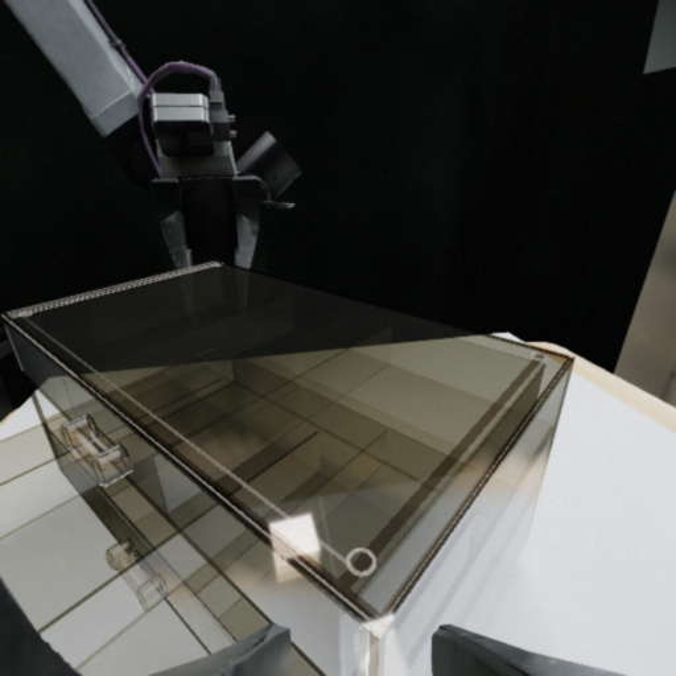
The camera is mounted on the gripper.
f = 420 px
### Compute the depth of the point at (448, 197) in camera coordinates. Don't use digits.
One hundred fifty-five centimetres.

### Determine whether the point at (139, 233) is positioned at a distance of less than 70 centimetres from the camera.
No.

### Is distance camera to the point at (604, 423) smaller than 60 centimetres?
Yes.

